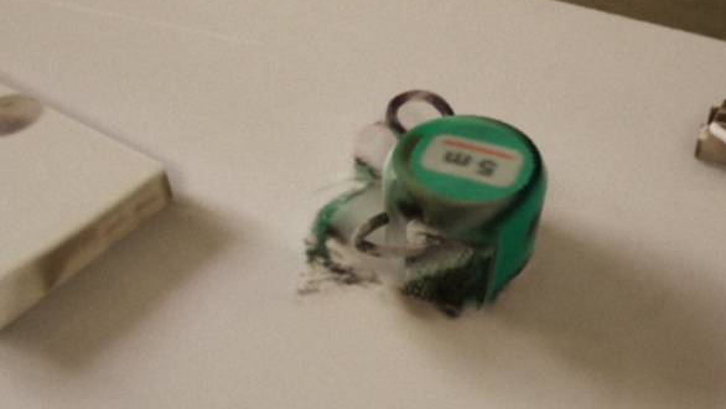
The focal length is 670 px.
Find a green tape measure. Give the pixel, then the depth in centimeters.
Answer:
(456, 176), 23.3 centimeters

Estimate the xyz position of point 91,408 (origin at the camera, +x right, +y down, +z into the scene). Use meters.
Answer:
(-0.088, 0.066, 0.217)

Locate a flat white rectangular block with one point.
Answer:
(42,216)

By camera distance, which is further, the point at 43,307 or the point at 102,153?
the point at 102,153

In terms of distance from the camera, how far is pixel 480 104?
34.0cm

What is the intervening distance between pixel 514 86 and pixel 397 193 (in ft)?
0.490

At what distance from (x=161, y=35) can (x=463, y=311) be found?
0.271 metres

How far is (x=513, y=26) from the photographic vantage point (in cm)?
40.2

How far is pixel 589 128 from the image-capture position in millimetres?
322

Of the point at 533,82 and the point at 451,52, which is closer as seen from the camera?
the point at 533,82

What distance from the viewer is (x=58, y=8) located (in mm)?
443

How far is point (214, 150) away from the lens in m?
0.320

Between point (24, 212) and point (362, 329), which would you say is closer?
point (362, 329)

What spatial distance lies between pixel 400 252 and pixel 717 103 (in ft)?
0.685

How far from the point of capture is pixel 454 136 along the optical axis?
250 mm

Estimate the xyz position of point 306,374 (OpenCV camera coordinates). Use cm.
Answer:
(-1.9, 5.7, 22.3)

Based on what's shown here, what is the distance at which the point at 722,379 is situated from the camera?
0.705 feet

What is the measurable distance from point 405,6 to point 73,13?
21.3 cm

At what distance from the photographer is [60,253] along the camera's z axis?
9.97 inches
